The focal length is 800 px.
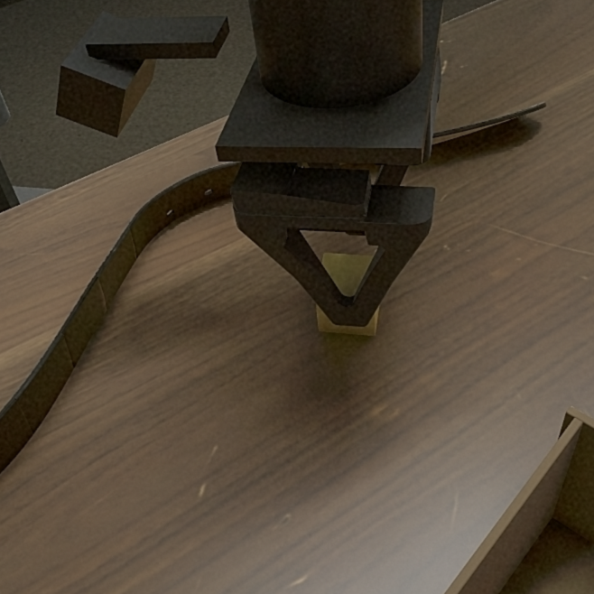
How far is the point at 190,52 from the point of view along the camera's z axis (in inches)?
11.02

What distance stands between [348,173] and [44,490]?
0.175 meters

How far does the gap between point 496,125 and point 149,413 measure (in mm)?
254

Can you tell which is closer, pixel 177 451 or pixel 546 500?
pixel 546 500

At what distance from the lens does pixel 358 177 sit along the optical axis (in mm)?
272

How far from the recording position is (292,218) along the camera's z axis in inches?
10.60

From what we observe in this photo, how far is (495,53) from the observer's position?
0.500m

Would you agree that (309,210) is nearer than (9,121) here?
Yes

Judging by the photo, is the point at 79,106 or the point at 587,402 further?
the point at 587,402

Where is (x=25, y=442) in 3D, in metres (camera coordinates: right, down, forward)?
(-0.114, 0.061, 0.335)

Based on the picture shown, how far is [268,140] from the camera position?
0.831ft

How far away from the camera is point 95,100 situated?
11.35 inches

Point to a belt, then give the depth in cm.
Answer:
(10, 421), 32.0 cm

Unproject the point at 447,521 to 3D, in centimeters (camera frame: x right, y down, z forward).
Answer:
(5.6, 8.3, 29.8)

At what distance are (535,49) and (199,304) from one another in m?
0.277

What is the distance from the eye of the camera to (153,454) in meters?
0.327

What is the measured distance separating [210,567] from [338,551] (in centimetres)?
4.7

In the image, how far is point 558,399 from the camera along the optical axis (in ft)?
1.079
